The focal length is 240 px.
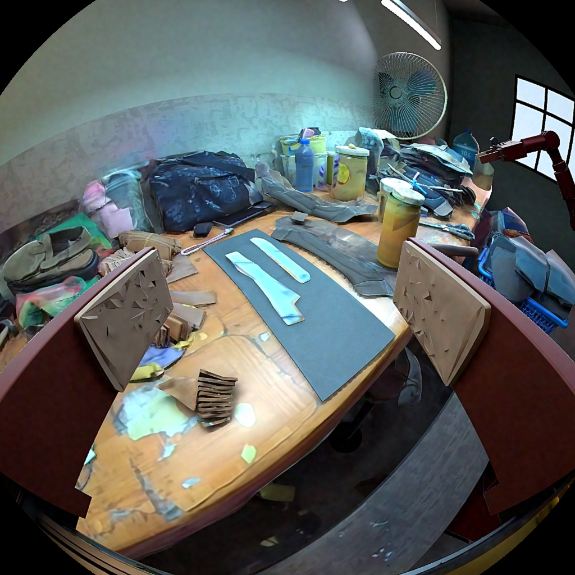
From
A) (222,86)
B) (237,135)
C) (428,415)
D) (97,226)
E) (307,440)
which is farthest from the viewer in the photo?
(428,415)

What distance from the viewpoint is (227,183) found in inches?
22.70

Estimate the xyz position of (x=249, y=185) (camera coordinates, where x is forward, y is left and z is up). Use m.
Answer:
(0.604, 0.105, 0.278)

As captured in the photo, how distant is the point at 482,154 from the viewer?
1.618 feet

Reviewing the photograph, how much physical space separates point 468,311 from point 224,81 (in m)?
0.851

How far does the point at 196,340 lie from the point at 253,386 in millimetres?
105

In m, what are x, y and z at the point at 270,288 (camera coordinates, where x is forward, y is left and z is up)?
(0.372, 0.026, -0.002)

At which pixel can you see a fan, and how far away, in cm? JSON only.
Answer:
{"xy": [397, 117], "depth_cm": 99.8}

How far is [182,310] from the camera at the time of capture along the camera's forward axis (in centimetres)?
32.3

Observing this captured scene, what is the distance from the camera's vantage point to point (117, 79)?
0.333m

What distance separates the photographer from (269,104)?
0.679m

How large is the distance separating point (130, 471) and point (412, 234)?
0.511 metres

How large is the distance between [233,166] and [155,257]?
24.18 inches

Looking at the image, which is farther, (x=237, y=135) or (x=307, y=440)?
(x=237, y=135)

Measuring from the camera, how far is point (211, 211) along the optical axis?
563 millimetres

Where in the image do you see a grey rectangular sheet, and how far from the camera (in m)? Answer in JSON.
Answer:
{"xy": [328, 337], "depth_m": 0.298}

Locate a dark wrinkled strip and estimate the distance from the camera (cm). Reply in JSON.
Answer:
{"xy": [278, 188], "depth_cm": 63.0}

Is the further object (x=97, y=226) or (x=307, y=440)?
(x=97, y=226)

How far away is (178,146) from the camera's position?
565 mm

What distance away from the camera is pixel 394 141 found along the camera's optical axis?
3.511 feet

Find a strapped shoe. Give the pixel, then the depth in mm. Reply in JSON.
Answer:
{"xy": [78, 272], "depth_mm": 341}
